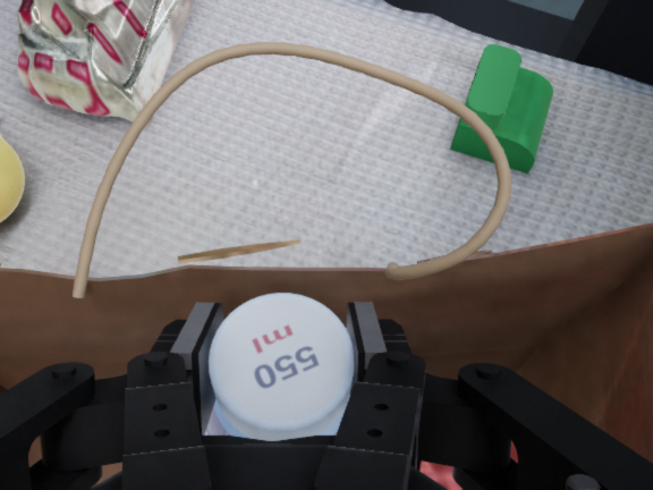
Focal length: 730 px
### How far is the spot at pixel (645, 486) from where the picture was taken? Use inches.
4.5 in

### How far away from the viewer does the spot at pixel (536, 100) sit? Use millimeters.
524 mm

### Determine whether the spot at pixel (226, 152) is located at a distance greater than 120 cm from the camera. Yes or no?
no

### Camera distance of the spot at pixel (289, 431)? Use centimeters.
16.9 cm

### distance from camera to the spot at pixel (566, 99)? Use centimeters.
56.5 cm

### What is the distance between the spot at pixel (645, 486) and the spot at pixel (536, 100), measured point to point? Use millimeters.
445 mm

